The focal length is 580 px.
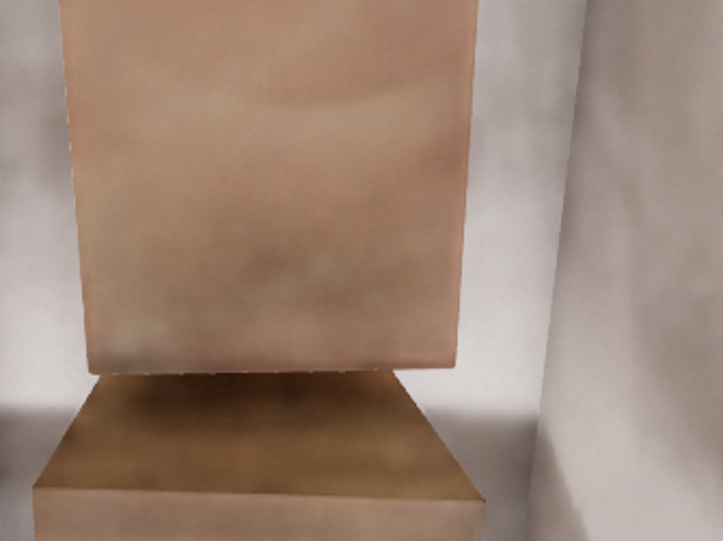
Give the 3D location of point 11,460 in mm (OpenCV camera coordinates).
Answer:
(-94, 51, 139)

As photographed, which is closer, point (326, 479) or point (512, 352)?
point (326, 479)

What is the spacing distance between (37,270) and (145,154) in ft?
0.25

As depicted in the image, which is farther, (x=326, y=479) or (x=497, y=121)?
(x=497, y=121)

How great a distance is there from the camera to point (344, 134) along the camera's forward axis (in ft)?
0.27

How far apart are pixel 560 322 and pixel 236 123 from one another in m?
0.11

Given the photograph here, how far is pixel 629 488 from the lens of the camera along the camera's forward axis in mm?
132

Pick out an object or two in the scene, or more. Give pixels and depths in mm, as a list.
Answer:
- light brown block (311, 240): 84 mm

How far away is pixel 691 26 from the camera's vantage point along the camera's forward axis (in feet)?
0.38

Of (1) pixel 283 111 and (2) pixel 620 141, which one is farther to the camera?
(2) pixel 620 141

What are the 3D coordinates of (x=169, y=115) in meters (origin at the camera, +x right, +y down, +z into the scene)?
(-0.027, -0.021, 0.076)

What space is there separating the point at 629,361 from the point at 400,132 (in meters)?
0.08

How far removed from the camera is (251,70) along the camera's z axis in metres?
0.08

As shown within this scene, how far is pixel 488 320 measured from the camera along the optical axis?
0.16 m

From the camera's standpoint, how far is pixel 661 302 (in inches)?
4.86

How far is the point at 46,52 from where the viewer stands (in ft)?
0.40

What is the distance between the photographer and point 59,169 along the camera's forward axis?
12.8 centimetres

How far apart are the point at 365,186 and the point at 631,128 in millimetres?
72
